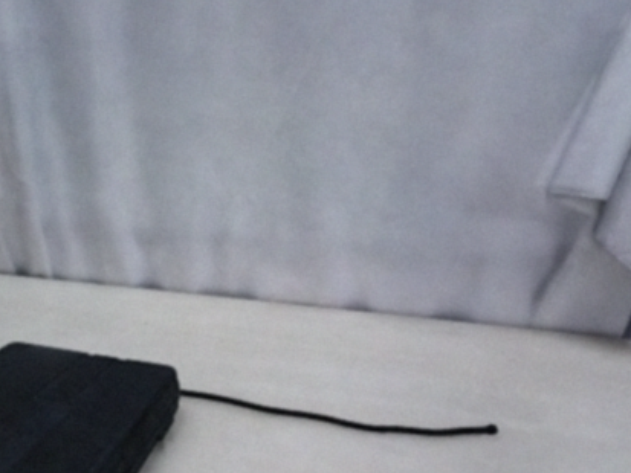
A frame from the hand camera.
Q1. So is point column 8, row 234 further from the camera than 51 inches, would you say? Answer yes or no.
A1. no

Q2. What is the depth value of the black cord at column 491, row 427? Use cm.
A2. 40.5 centimetres

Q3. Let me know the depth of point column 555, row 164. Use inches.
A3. 25.4 inches

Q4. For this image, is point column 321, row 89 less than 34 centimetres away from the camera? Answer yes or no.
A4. no

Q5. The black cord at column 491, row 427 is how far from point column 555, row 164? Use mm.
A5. 419 millimetres

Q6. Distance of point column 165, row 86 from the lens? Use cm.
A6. 62.0 centimetres

